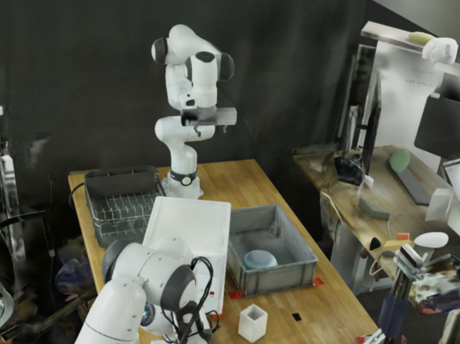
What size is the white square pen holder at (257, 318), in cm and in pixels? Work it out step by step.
Actual size ≈ 12.5 cm
Edge pixels: (250, 342), (255, 304)
Size in the image = √((255 - 250)² + (342 - 304)²) = 38 px
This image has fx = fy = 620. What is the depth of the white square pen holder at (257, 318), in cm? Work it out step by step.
Depth = focal length × actual size / size in the image = 620 × 12.5 / 38 = 203.9 cm
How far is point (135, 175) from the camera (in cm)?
265.8
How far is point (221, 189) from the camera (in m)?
2.903
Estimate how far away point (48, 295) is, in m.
2.819
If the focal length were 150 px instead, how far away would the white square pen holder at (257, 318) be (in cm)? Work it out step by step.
Depth = focal length × actual size / size in the image = 150 × 12.5 / 38 = 49.3 cm
